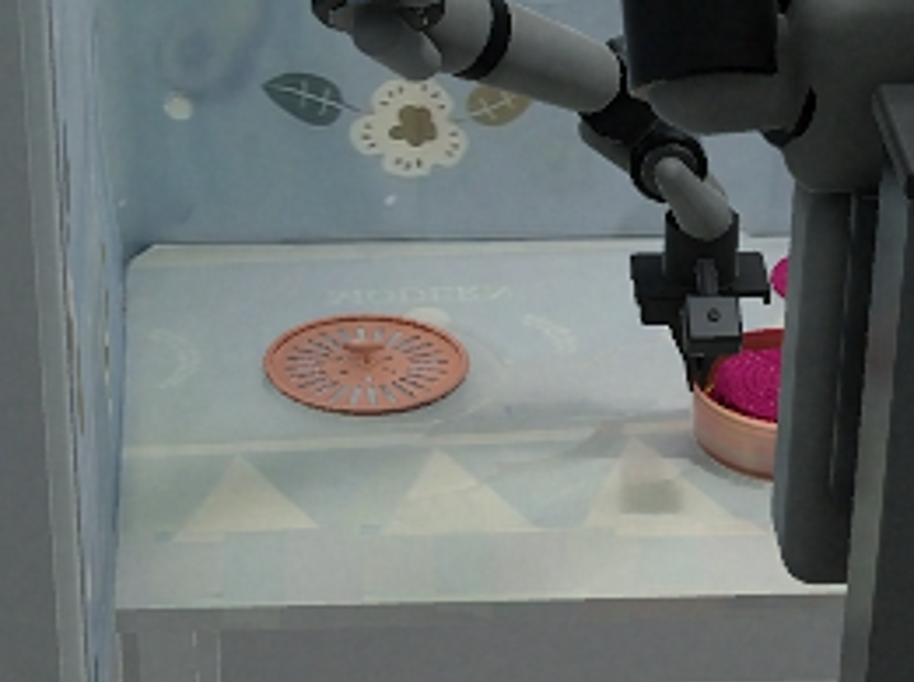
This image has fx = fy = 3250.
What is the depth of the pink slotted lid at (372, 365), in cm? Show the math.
Actual size ≈ 16.3 cm
Edges: (263, 365), (468, 365)
Apparent size = 468 - 263 = 205 px
Distance = focal length * actual size / apparent size = 3250 * 16.3 / 205 = 258.4 cm
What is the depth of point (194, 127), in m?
2.718
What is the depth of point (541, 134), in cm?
276.2
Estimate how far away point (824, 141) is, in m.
1.989
